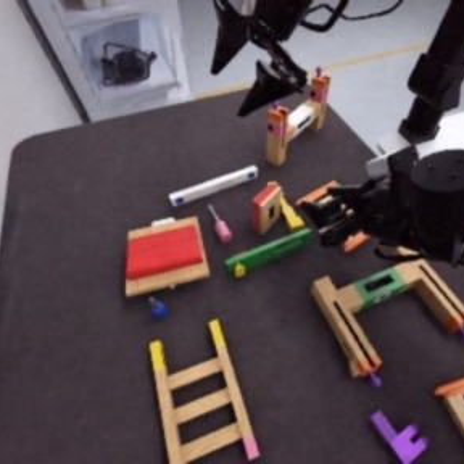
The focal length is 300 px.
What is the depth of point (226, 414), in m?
0.363
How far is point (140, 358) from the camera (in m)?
0.402
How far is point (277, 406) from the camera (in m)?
0.367
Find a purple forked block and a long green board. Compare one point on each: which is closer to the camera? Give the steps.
Purple forked block: at (398, 450), depth: about 32.9 cm
Long green board: at (266, 253), depth: about 46.3 cm
Depths: 32.9 < 46.3
Closer to the camera: purple forked block
